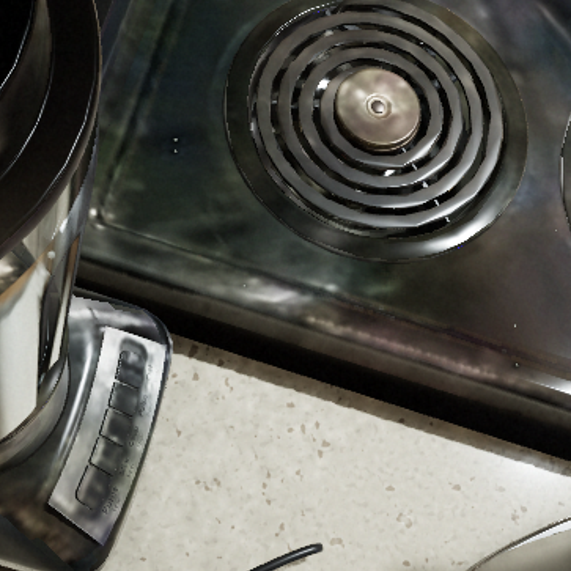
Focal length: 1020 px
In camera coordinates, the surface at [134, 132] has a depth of 0.598 m.
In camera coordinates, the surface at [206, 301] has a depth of 0.571 m.
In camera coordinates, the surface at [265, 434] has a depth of 0.597 m.
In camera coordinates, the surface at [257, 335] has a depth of 0.611 m.
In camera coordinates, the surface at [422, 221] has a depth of 0.599 m.
